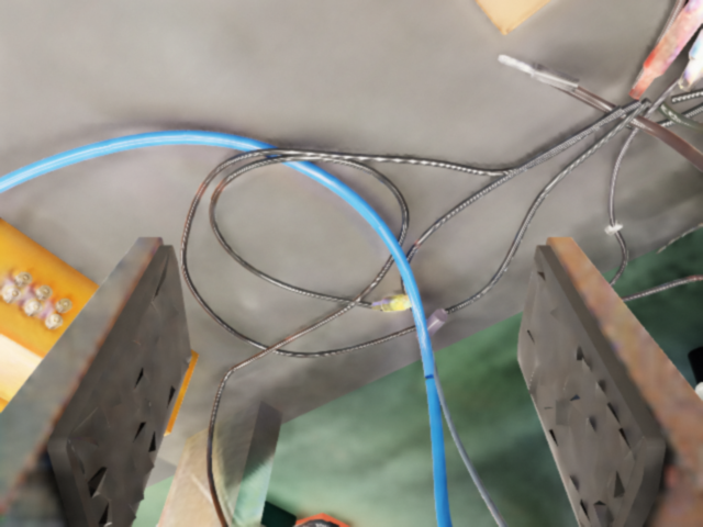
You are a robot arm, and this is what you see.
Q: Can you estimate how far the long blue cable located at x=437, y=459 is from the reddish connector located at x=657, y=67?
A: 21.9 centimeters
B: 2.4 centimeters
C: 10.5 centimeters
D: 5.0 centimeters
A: A
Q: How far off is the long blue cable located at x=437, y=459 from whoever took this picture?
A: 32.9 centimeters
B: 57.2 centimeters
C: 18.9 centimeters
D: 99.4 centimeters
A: A
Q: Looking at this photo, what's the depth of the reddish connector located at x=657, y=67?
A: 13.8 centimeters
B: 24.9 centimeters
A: B
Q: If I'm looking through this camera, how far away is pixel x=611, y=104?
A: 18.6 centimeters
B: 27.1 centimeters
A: B
